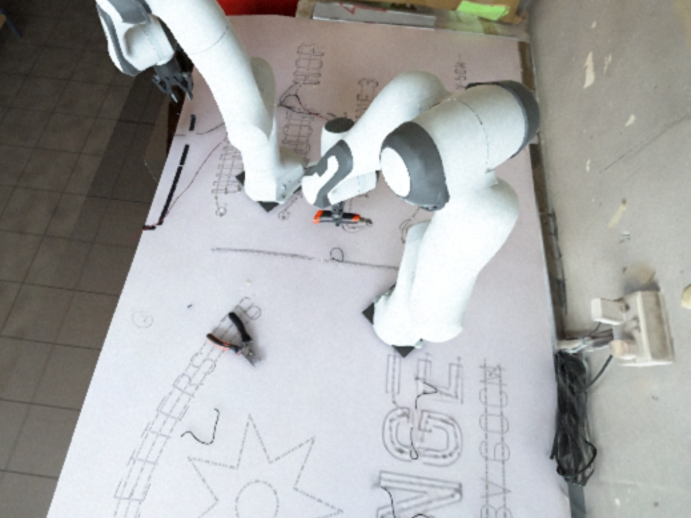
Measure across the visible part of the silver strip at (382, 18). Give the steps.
Real size ≈ 49.8 cm
Edge pixels: (314, 10), (435, 25)
Apparent size = √((435 - 314)² + (25 - 10)²) = 122 px
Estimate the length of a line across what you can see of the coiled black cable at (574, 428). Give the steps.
Real size ≈ 30.9 cm
Edge pixels: (572, 483), (577, 357)
Apparent size = √((577 - 572)² + (483 - 357)²) = 126 px
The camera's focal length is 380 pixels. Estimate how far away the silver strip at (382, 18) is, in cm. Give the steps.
Distance = focal length · real size / apparent size = 380 · 49.8 / 122 = 155.1 cm
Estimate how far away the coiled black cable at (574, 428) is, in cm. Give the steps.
Distance = focal length · real size / apparent size = 380 · 30.9 / 126 = 93.2 cm
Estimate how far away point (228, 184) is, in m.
1.284
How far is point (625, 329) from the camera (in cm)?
83.1
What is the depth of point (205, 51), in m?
0.758
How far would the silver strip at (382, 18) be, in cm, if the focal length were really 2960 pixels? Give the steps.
Distance = focal length · real size / apparent size = 2960 · 49.8 / 122 = 1208.3 cm
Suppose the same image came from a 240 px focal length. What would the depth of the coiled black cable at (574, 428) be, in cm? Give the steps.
Distance = focal length · real size / apparent size = 240 · 30.9 / 126 = 58.9 cm
